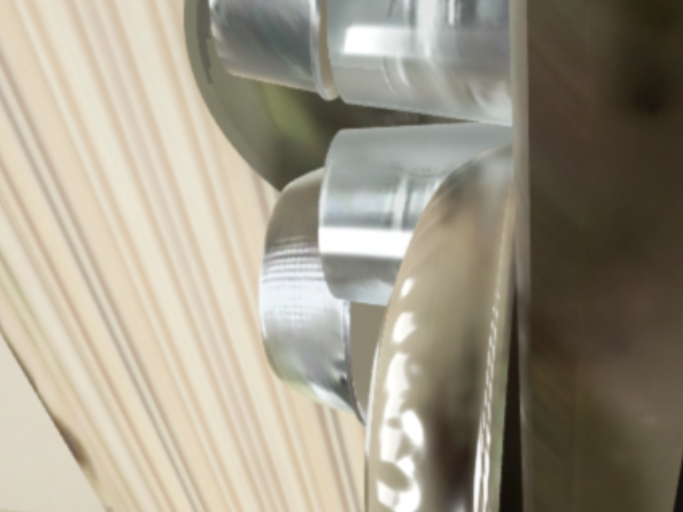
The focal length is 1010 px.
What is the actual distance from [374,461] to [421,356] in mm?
27

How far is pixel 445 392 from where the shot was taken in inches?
7.70

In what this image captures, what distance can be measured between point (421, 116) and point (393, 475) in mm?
560

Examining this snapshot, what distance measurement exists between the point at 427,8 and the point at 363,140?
0.414ft

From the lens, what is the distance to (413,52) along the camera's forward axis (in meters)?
0.50

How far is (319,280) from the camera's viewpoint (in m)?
0.65

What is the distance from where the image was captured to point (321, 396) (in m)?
0.70

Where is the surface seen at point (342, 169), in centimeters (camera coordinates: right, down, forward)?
(0.1, -5.0, 59.0)

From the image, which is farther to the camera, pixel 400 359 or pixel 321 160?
pixel 321 160

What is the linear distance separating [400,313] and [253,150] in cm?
60.5

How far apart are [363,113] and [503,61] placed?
0.28 m

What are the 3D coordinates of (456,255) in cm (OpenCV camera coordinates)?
(2.4, 0.0, 21.0)

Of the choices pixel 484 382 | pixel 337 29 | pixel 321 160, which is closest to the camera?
pixel 484 382

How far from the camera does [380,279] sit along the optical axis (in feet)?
1.94

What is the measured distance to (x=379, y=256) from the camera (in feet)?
1.91

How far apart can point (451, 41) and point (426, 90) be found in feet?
0.10

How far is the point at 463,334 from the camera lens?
7.79 inches

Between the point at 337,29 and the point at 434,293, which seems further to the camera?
the point at 337,29

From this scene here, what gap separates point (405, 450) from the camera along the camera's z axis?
0.656 ft

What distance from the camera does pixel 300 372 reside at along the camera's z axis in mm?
687

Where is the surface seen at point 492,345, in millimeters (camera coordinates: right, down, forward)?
(28, 17, 188)

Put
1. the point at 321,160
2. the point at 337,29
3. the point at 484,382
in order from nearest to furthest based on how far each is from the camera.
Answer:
the point at 484,382 < the point at 337,29 < the point at 321,160

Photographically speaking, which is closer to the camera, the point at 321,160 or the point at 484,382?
the point at 484,382
